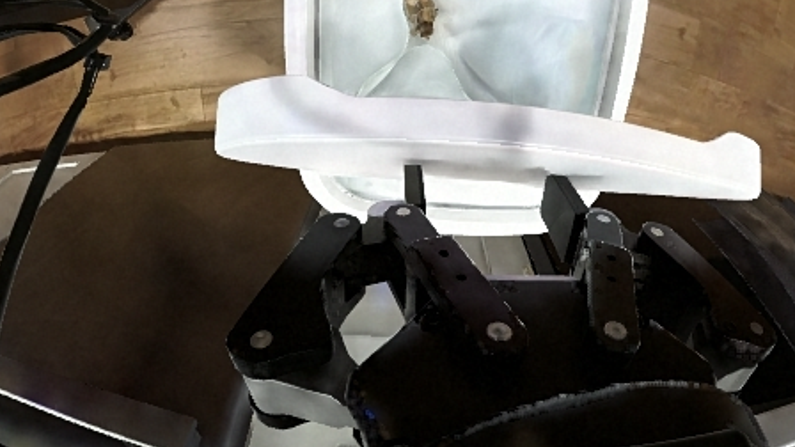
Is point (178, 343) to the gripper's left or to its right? left
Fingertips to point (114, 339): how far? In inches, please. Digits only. 16.6
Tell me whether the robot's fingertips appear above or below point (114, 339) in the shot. Above
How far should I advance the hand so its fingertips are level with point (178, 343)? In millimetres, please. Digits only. 95
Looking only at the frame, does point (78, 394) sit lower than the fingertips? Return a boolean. True
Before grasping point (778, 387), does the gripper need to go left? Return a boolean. False
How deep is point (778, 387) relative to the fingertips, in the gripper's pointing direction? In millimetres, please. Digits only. 16
